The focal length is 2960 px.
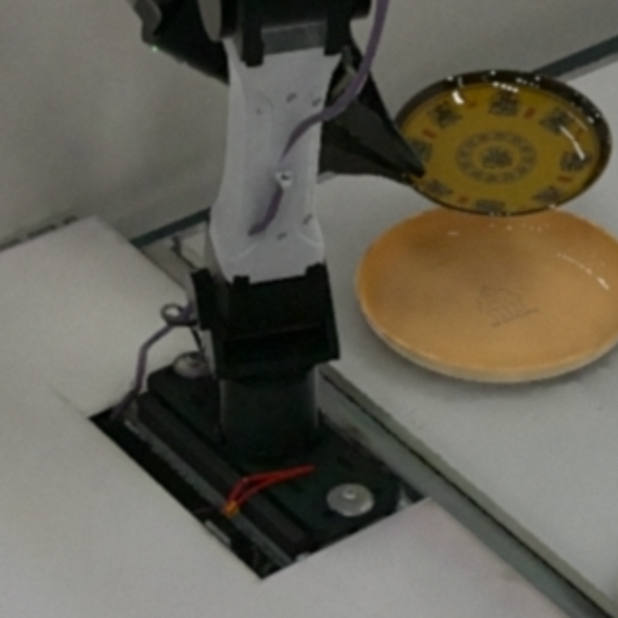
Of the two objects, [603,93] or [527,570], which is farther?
[603,93]

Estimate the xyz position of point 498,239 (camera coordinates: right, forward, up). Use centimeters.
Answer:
(13.5, 210.7, 5.0)

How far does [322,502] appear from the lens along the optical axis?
186.2cm

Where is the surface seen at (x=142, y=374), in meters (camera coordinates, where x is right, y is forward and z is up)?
(-0.109, 1.942, -0.043)

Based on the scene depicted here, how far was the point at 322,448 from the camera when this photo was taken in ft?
6.26

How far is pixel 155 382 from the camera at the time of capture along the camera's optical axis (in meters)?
1.97

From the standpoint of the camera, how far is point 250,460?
1893mm

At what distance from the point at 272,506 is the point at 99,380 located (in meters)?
0.18

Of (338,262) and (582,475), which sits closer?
(582,475)

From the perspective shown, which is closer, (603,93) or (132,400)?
(132,400)

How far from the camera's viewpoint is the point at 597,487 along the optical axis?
1.90 metres

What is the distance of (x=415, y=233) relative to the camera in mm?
2097

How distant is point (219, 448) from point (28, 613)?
18.2 centimetres

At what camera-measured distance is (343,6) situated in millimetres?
1669

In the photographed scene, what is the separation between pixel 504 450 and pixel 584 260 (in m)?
0.21

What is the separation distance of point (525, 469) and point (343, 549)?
0.469ft

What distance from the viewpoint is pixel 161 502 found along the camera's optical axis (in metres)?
1.89
